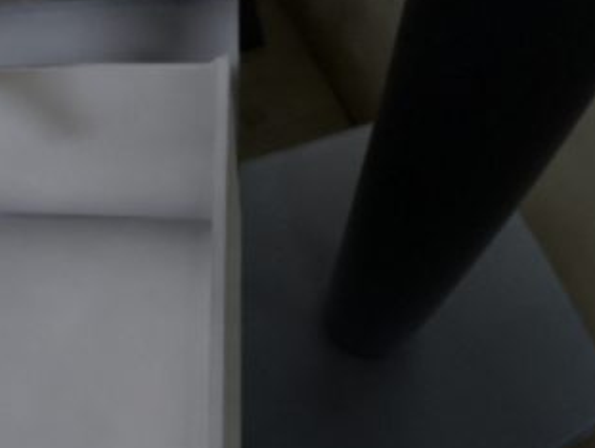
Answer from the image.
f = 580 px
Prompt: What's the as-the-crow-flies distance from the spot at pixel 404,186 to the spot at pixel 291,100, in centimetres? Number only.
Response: 89.1

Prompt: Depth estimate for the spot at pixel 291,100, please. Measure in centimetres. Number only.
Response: 124.5

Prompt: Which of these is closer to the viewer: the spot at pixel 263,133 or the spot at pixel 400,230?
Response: spot at pixel 400,230

